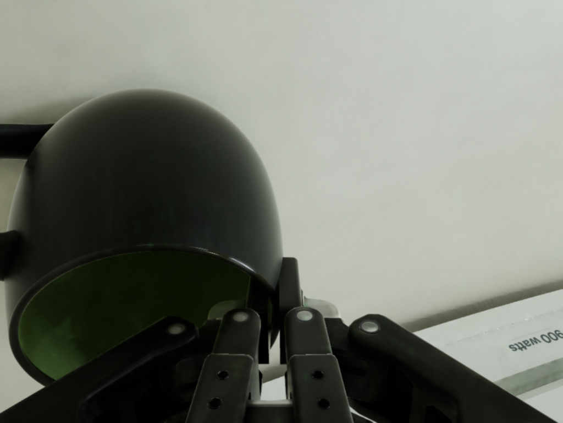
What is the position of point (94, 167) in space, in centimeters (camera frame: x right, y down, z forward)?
(-5.9, -1.4, 15.5)

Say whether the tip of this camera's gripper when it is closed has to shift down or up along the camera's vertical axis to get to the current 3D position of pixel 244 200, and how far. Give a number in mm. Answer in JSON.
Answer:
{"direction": "up", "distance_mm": 30}

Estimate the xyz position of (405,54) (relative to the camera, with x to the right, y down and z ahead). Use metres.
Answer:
(0.068, -0.086, 0.272)

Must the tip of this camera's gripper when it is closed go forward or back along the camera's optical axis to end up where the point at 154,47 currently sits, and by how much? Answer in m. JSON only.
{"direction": "forward", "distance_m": 0.035}

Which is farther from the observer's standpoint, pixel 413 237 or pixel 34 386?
pixel 413 237

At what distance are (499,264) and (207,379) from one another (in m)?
0.357

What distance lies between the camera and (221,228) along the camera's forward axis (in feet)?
0.497

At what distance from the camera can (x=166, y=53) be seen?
22.9 centimetres

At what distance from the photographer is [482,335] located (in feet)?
1.279

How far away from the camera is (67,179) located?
15.4cm

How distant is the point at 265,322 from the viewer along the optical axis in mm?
155

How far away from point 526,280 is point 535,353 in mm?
84

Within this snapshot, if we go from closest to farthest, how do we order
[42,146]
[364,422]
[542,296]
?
[364,422], [42,146], [542,296]

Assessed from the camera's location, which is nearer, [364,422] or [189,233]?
[364,422]

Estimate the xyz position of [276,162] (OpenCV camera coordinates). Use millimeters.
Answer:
(-3, -28, 282)

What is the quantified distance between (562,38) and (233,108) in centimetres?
20.9

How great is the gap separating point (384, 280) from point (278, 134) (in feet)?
0.523

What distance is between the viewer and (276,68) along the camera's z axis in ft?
0.824

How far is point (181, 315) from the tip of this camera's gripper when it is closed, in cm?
6.6

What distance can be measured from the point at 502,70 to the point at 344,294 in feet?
0.603

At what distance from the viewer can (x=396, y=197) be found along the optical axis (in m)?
0.329

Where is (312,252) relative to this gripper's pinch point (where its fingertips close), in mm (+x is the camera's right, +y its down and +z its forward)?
(23, 1, 140)

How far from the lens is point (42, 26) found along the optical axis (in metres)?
0.206

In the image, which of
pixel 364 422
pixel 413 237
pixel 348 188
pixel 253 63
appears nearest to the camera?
pixel 364 422

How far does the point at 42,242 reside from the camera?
0.476 feet

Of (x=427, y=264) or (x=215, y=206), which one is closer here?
(x=215, y=206)

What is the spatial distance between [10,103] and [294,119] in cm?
13.7
